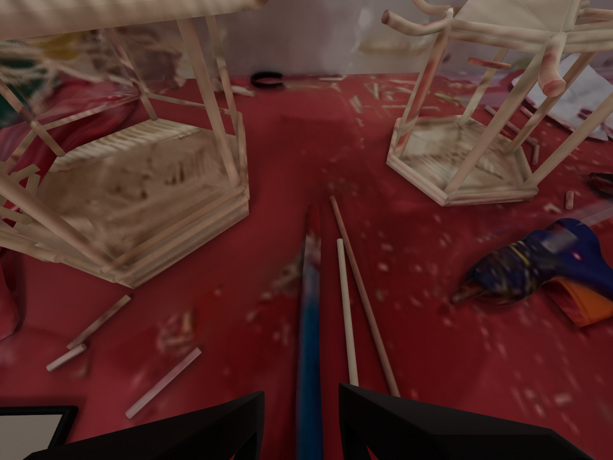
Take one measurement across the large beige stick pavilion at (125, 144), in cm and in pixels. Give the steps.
Physical span ≈ 19.5 cm
Edge pixels: (19, 144), (246, 144)
Apparent span = 246 − 19 = 227 px
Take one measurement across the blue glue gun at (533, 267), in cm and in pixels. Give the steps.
Physical span ≈ 9.3 cm
Edge pixels: (471, 267), (610, 267)
Apparent span = 610 − 471 = 139 px
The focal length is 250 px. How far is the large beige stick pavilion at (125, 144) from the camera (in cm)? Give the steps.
Distance from the camera = focal length × physical span ÷ apparent span = 250 × 19.5 ÷ 227 = 21.5 cm
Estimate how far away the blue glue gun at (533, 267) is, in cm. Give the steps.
Distance from the camera = focal length × physical span ÷ apparent span = 250 × 9.3 ÷ 139 = 16.7 cm
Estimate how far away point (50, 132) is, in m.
0.258
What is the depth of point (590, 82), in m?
0.338
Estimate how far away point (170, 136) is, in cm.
26.7
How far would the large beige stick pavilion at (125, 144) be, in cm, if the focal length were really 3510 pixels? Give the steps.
Distance from the camera = focal length × physical span ÷ apparent span = 3510 × 19.5 ÷ 227 = 301.5 cm
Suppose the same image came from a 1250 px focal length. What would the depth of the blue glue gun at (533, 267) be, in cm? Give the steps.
Distance from the camera = focal length × physical span ÷ apparent span = 1250 × 9.3 ÷ 139 = 83.6 cm
